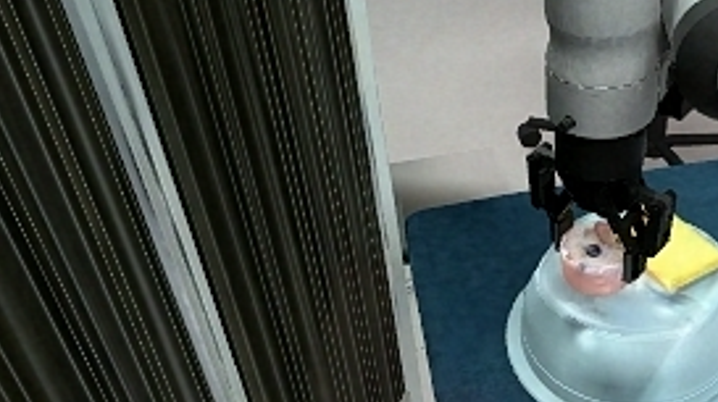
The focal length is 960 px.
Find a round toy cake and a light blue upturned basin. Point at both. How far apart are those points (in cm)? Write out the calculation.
Round toy cake: at (582, 256), depth ≈ 86.2 cm
Light blue upturned basin: at (577, 345), depth ≈ 88.7 cm
Offset across the image ≈ 8.3 cm
Depth offset = 88.7 - 86.2 = 2.5 cm
Total distance = sqrt(offset across the image^2 + depth offset^2) = sqrt(8.3^2 + 2.5^2) = 8.7 cm
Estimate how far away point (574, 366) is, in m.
0.90
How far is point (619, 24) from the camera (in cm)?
68.2
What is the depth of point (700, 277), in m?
0.91
